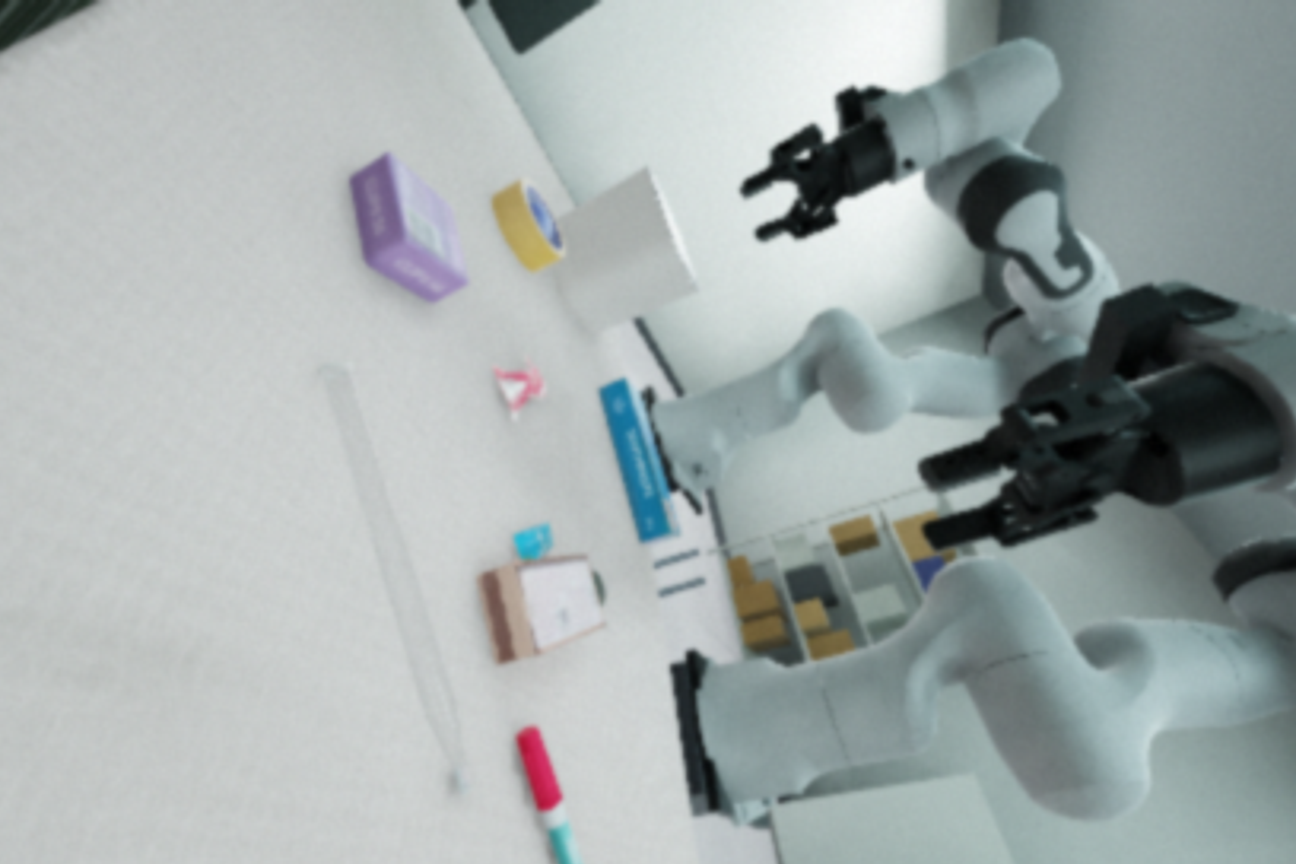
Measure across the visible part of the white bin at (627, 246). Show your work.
Physical size ~ 16.8 cm
Edge pixels: (556, 286), (676, 226)
Size in the image = sqrt((676 - 556)**2 + (286 - 226)**2) = 134 px
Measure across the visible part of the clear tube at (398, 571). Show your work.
Physical size ~ 22.3 cm
Edge pixels: (333, 362), (467, 793)
Size in the image = sqrt((467 - 333)**2 + (793 - 362)**2) = 451 px
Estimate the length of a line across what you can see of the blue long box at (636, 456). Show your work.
Physical size ~ 21.7 cm
Edge pixels: (615, 381), (661, 543)
Size in the image = sqrt((661 - 615)**2 + (543 - 381)**2) = 168 px
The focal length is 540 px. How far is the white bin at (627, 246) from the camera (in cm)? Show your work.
Distance = focal length * physical size / size in the image = 540 * 16.8 / 134 = 67.7 cm
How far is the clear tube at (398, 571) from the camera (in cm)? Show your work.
Distance = focal length * physical size / size in the image = 540 * 22.3 / 451 = 26.7 cm
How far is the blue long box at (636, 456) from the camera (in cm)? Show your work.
Distance = focal length * physical size / size in the image = 540 * 21.7 / 168 = 69.8 cm
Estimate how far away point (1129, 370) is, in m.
0.346
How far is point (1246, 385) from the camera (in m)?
0.281
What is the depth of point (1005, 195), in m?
0.588
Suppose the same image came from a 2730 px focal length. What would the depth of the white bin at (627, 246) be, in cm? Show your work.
Distance = focal length * physical size / size in the image = 2730 * 16.8 / 134 = 342.3 cm
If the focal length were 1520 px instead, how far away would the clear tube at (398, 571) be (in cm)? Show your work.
Distance = focal length * physical size / size in the image = 1520 * 22.3 / 451 = 75.2 cm
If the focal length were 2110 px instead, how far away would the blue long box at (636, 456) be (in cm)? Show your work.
Distance = focal length * physical size / size in the image = 2110 * 21.7 / 168 = 272.5 cm
